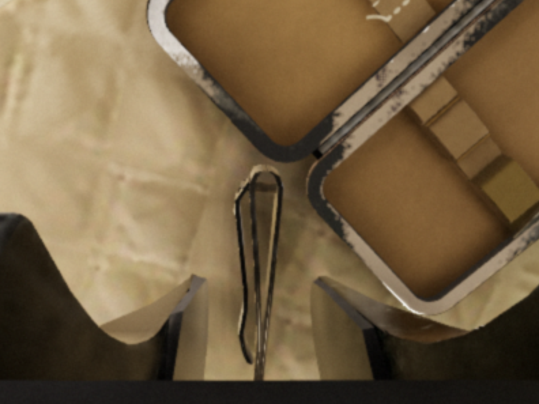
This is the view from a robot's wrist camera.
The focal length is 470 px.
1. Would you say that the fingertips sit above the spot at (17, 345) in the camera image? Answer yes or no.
yes
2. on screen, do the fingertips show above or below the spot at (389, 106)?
below
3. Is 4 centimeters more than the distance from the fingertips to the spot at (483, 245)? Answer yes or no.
no
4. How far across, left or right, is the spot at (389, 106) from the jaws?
right by 3.6 centimeters
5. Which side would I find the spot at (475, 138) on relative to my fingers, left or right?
right
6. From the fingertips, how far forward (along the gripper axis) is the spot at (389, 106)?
about 2.2 centimeters
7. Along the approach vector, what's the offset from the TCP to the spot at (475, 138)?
about 1.8 centimeters
